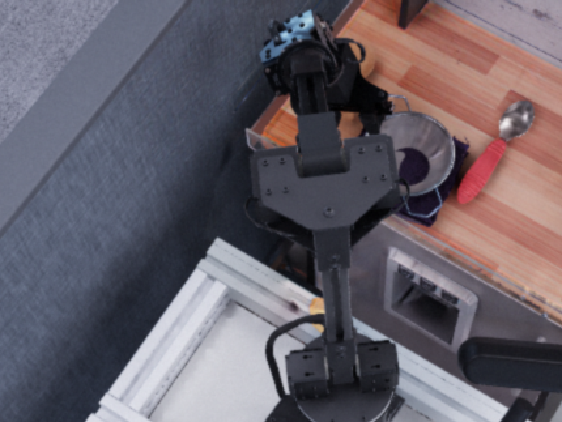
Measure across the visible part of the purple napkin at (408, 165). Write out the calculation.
Physical span ≈ 3.2 cm
Edge pixels: (398, 167), (429, 164)
Span in the image = √((429 − 398)² + (167 − 164)²) = 31 px
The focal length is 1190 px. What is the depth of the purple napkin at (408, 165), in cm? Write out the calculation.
Depth = focal length × physical span / span in the image = 1190 × 3.2 / 31 = 122.8 cm
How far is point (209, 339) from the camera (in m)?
1.263
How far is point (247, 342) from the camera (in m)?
1.257
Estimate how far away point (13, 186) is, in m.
1.054
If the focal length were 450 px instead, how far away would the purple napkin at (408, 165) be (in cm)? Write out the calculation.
Depth = focal length × physical span / span in the image = 450 × 3.2 / 31 = 46.5 cm
